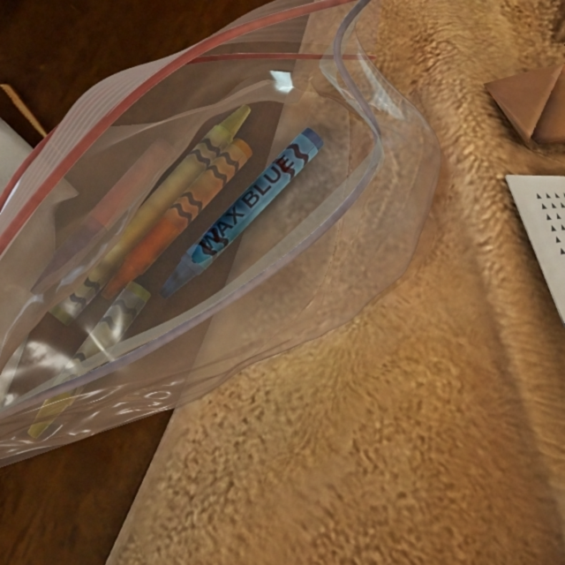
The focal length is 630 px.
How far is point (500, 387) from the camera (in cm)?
18.3
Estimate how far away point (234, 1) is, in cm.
23.2
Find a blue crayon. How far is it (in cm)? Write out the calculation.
Position in the image: (216, 239)
Endpoints: (193, 263), (317, 134)
Span in the image = √((317 − 193)² + (263 − 134)²) = 179 px
True span ≈ 5.4 cm
Distance from the camera = focal length × true span / span in the image = 630 × 5.4 / 179 = 19.0 cm
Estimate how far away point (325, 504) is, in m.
0.18
